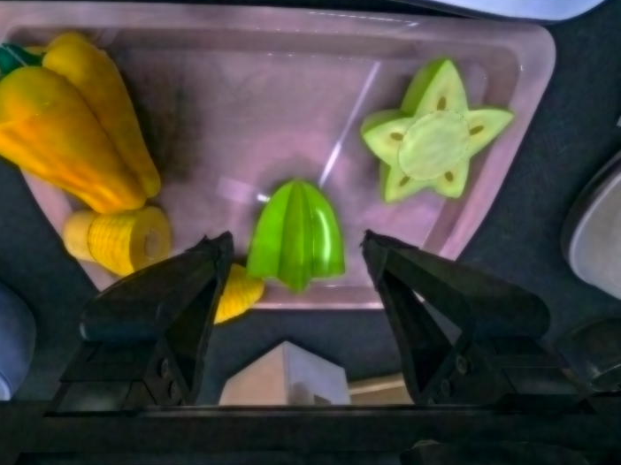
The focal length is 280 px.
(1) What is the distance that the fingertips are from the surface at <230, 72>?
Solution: 7.3cm
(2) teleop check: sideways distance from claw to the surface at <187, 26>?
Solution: Left by 3.9cm
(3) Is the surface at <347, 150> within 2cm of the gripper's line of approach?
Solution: No
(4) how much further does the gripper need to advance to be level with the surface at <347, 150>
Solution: 1.8cm
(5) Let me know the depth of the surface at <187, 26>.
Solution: 9.6cm
